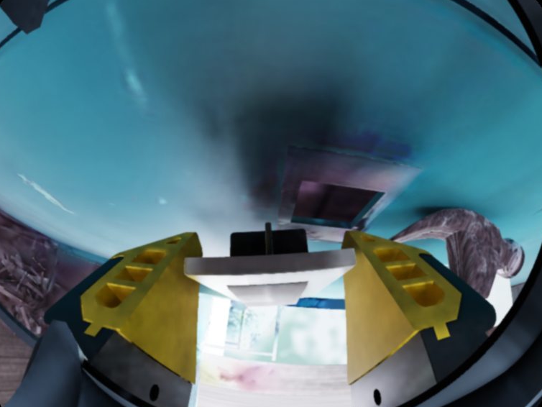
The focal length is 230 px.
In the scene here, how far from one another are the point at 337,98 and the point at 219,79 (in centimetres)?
3.7

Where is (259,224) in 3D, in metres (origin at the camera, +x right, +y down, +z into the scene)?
(-0.009, 0.016, 0.171)

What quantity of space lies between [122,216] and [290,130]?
0.205 m

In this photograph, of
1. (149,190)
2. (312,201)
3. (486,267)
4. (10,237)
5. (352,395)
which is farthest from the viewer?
(10,237)

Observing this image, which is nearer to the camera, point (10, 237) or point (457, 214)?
point (457, 214)

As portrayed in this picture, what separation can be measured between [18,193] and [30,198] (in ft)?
0.139

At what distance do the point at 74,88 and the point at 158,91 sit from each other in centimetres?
4.2

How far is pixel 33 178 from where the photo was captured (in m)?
0.150

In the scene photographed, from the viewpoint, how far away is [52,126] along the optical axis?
0.269 feet

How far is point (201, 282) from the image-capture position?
0.280 feet

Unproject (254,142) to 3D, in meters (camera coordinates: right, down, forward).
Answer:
(-0.006, -0.024, 0.089)

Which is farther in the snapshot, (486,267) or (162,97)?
(486,267)

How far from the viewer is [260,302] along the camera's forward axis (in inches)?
5.17

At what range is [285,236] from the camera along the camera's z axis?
10.9 centimetres

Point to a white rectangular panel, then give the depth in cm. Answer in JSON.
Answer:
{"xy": [300, 272], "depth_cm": 7.3}

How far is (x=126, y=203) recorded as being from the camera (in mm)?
168

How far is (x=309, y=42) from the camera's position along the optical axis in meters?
0.049

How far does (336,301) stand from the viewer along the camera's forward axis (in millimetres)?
821
